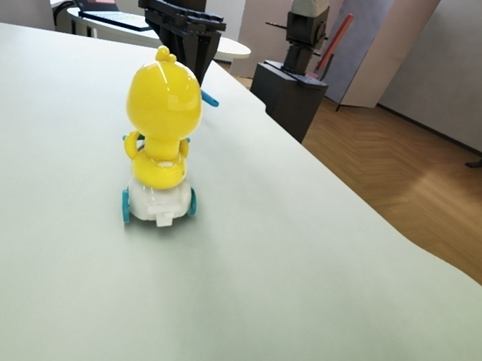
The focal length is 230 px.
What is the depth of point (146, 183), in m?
0.169
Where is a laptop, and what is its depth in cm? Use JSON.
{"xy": [106, 10], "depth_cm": 121.5}
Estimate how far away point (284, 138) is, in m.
0.386
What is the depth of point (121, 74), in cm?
46.6
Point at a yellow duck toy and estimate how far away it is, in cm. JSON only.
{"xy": [148, 102], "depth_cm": 13.7}
